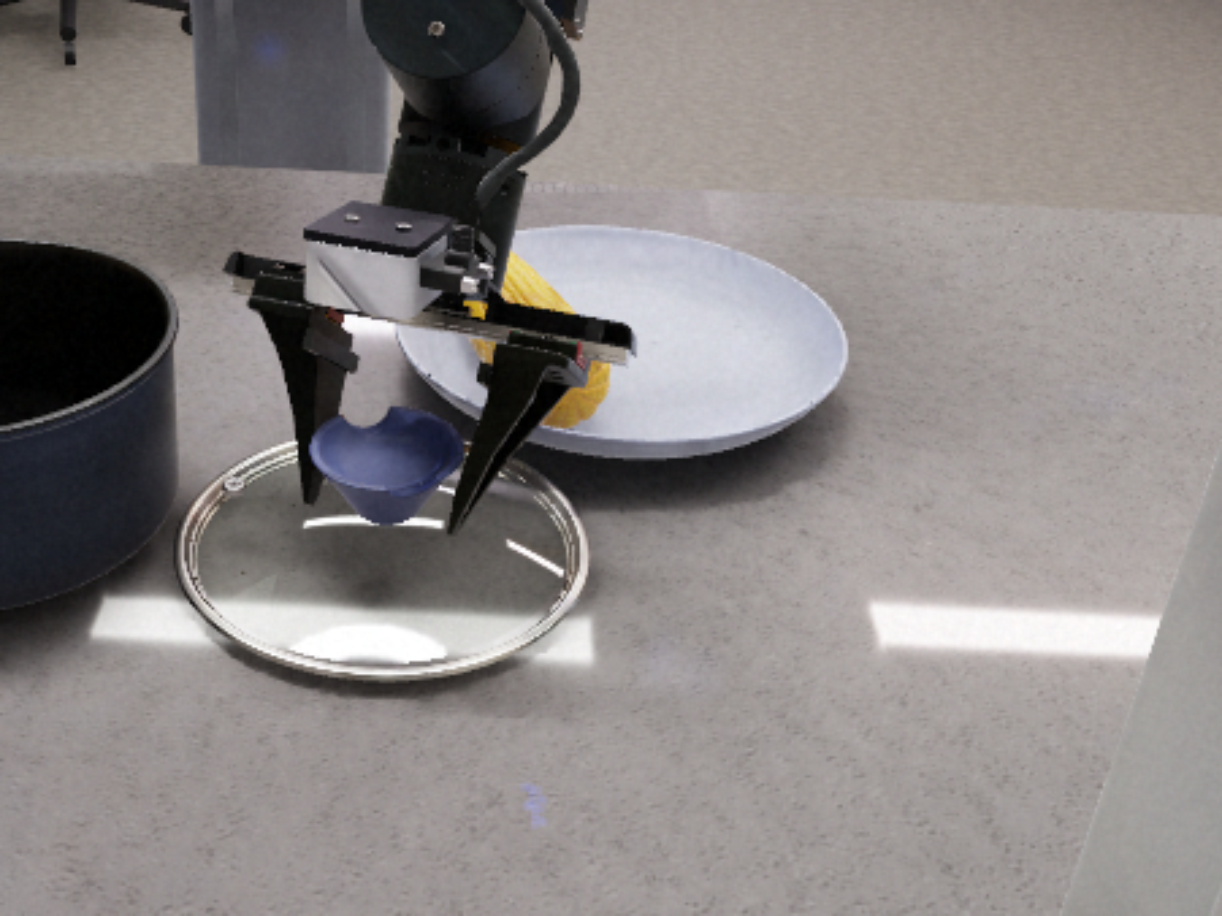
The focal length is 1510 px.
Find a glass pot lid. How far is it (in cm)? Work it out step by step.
Pixel: (334, 594)
Edges: (174, 543), (590, 543)
Size in the image = 590 - 174 = 416 px
Actual size ≈ 17.1 cm
Distance = focal length * actual size / size in the image = 1510 * 17.1 / 416 = 62.1 cm
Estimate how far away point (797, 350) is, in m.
0.772
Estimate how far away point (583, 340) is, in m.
0.600
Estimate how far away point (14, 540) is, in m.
0.569
